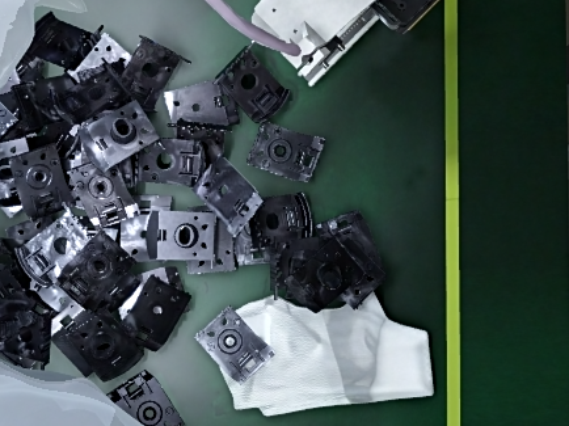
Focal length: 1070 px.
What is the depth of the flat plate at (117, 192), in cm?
84.7
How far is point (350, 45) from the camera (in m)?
0.858
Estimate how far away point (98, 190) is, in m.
0.823
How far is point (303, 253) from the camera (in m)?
0.828
